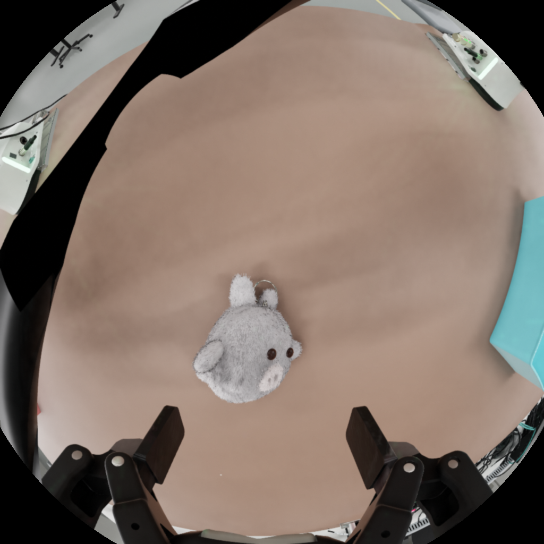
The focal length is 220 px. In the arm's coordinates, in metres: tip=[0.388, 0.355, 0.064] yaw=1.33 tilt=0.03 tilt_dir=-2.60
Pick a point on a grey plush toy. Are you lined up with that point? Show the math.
Grey plush toy: at (236, 345)
Spot straight below the gripper: (266, 364)
Gap right in the picture: about -0.020 m
Gap up in the picture: about 0.019 m
Picture right, in the arm's axes = (cos(yaw), sin(yaw)) = (cos(1.33), sin(1.33)) = (0.238, 0.971)
Picture up, in the arm's axes = (-sin(yaw), cos(yaw)) = (-0.971, 0.238)
Move = gap right * picture right + gap up * picture up = -0.020 * (0.238, 0.971) + 0.019 * (-0.971, 0.238) = (-0.023, -0.015) m
Goal = tip + move = (0.388, 0.355) + (-0.023, -0.015) = (0.365, 0.340) m
Distance to move = sqrt((-0.023)^2 + (-0.015)^2) = 0.027 m
Lined up (within 0.02 m)? 0.027 >= 0.02, so no
